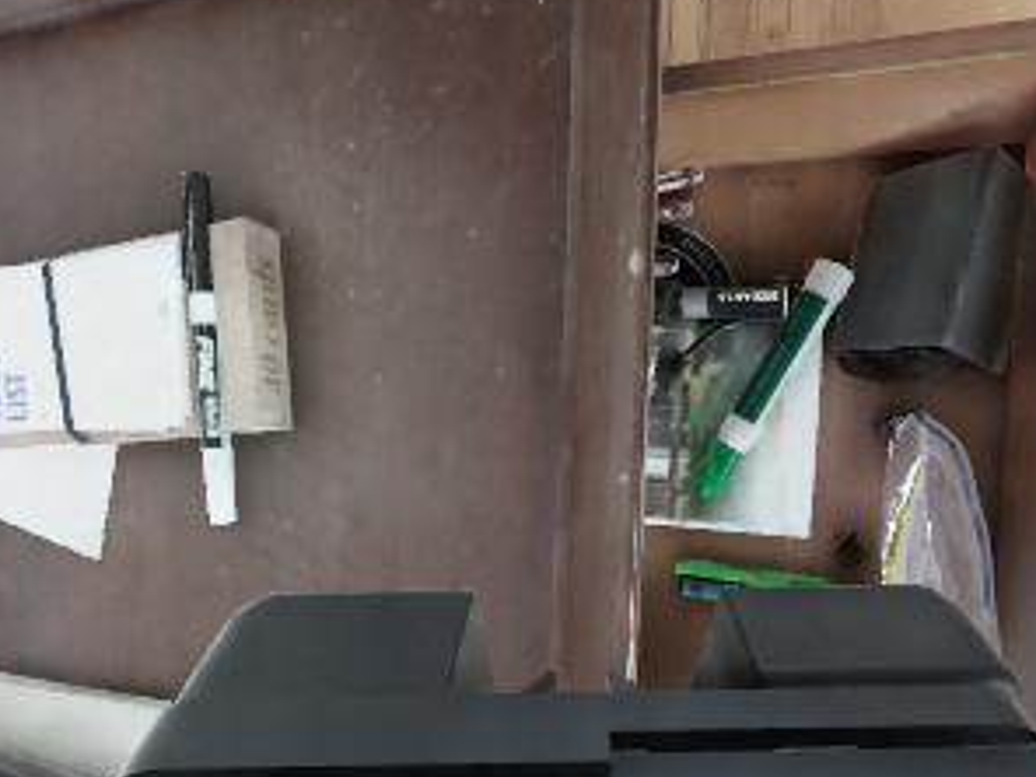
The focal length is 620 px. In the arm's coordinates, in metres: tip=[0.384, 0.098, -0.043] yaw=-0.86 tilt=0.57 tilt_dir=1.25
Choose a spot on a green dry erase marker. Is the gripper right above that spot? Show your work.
Green dry erase marker: at (761, 390)
Going straight down, the gripper lands at: (611, 647)
Offset right in the image ≈ 0.042 m
Offset up in the image ≈ 0.083 m
Image right, in the arm's axes = (cos(yaw), sin(yaw)) = (cos(-0.86), sin(-0.86)) = (0.652, -0.758)
Image up, in the arm's axes = (-sin(yaw), cos(yaw)) = (0.758, 0.652)
Move = offset right · image right + offset up · image up = 0.042 · (0.652, -0.758) + 0.083 · (0.758, 0.652) = (0.090, 0.022) m
New position = tip + move = (0.384, 0.098) + (0.090, 0.022) = (0.474, 0.120) m
Length of the move = √(0.090² + 0.022²) = 0.093 m
Lined up (within 0.02 m)? 0.093 ≥ 0.02, so no
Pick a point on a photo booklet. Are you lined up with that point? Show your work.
Photo booklet: at (736, 351)
Going straight down, the gripper lands at: (611, 647)
Offset right in the image ≈ 0.031 m
Offset up in the image ≈ 0.103 m
Image right, in the arm's axes = (cos(yaw), sin(yaw)) = (cos(-0.86), sin(-0.86)) = (0.652, -0.758)
Image up, in the arm's axes = (-sin(yaw), cos(yaw)) = (0.758, 0.652)
Move = offset right · image right + offset up · image up = 0.031 · (0.652, -0.758) + 0.103 · (0.758, 0.652) = (0.098, 0.044) m
New position = tip + move = (0.384, 0.098) + (0.098, 0.044) = (0.482, 0.142) m
Length of the move = √(0.098² + 0.044²) = 0.107 m
Lined up (within 0.02 m)? 0.107 ≥ 0.02, so no
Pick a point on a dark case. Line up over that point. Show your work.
Dark case: at (946, 222)
Going straight down, the gripper lands at: (611, 647)
Offset right in the image ≈ 0.112 m
Offset up in the image ≈ 0.144 m
Image right, in the arm's axes = (cos(yaw), sin(yaw)) = (cos(-0.86), sin(-0.86)) = (0.652, -0.758)
Image up, in the arm's axes = (-sin(yaw), cos(yaw)) = (0.758, 0.652)
Move = offset right · image right + offset up · image up = 0.112 · (0.652, -0.758) + 0.144 · (0.758, 0.652) = (0.182, 0.009) m
New position = tip + move = (0.384, 0.098) + (0.182, 0.009) = (0.566, 0.107) m
Length of the move = √(0.182² + 0.009²) = 0.182 m
Already lined up (within 0.02 m)? 0.182 ≥ 0.02, so no
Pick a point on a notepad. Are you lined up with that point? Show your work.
Notepad: at (131, 376)
Going straight down, the gripper lands at: (611, 647)
Offset right in the image ≈ -0.197 m
Offset up in the image ≈ 0.090 m
Image right, in the arm's axes = (cos(yaw), sin(yaw)) = (cos(-0.86), sin(-0.86)) = (0.652, -0.758)
Image up, in the arm's axes = (-sin(yaw), cos(yaw)) = (0.758, 0.652)
Move = offset right · image right + offset up · image up = -0.197 · (0.652, -0.758) + 0.090 · (0.758, 0.652) = (-0.060, 0.208) m
New position = tip + move = (0.384, 0.098) + (-0.060, 0.208) = (0.324, 0.306) m
Length of the move = √((-0.060)² + 0.208²) = 0.216 m
Lined up (within 0.02 m)? 0.216 ≥ 0.02, so no
